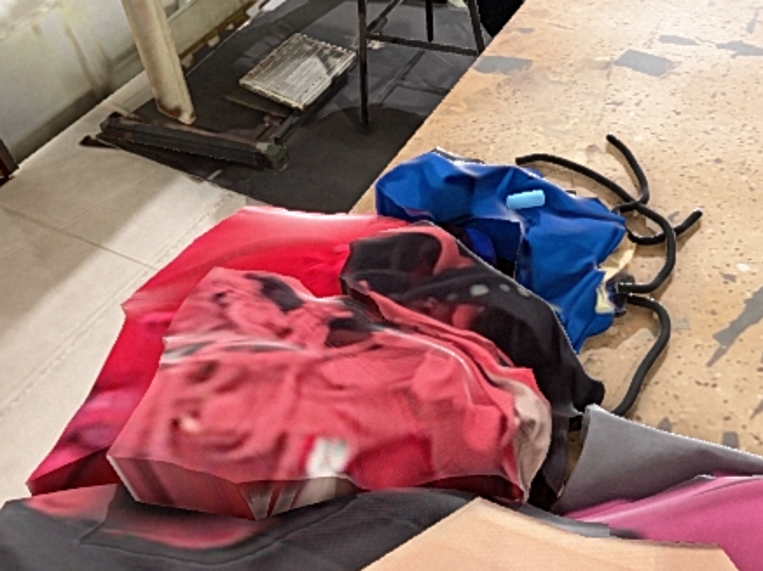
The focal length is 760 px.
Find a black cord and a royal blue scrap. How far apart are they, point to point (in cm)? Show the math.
Black cord: at (662, 337), depth ≈ 46.6 cm
Royal blue scrap: at (577, 247), depth ≈ 50.5 cm
Difference across the image ≈ 7.3 cm
Depth difference = 50.5 − 46.6 = 3.9 cm
Distance = √(difference across the image² + depth difference²) = √(7.3² + 3.9²) = 8.3 cm
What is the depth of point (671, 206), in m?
0.56
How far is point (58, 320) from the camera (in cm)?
170.6
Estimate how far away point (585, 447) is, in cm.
36.6
